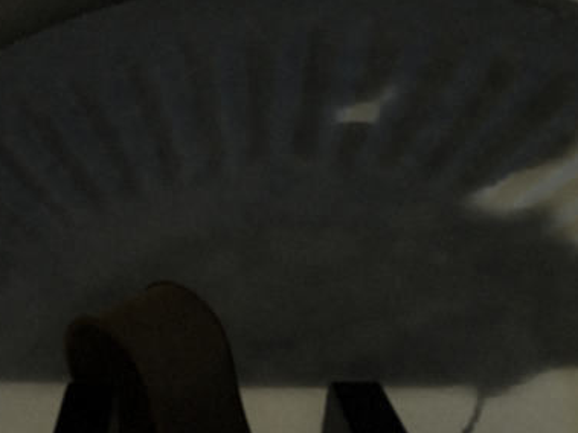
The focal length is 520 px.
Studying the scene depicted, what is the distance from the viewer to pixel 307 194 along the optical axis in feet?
0.329

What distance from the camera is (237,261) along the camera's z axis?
106 millimetres

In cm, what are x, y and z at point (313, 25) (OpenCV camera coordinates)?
(0.3, -2.7, 7.8)

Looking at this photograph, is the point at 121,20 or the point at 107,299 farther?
the point at 107,299

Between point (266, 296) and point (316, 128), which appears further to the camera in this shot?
point (266, 296)

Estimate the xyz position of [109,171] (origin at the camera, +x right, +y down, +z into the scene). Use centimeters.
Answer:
(-3.1, -0.8, 8.7)

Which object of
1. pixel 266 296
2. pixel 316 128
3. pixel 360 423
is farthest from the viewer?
pixel 266 296

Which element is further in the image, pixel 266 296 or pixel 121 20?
pixel 266 296

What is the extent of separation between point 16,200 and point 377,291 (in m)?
0.074

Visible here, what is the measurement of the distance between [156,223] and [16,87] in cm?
3.6

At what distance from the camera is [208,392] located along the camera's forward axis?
6.3cm

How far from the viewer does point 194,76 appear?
0.079m

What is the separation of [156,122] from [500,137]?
0.056 m

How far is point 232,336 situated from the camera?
112 millimetres

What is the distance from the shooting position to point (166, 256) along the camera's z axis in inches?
4.04

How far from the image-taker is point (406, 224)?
108 mm

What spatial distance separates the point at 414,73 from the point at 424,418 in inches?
3.24

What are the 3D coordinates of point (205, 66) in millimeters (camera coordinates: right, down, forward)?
(-13, -23, 78)

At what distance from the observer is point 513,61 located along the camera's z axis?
8.5 cm

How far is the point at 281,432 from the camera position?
0.409 feet

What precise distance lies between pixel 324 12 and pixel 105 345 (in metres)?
0.057

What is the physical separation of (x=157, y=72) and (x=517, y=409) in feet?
0.366

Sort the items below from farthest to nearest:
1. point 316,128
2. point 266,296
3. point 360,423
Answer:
point 266,296
point 316,128
point 360,423
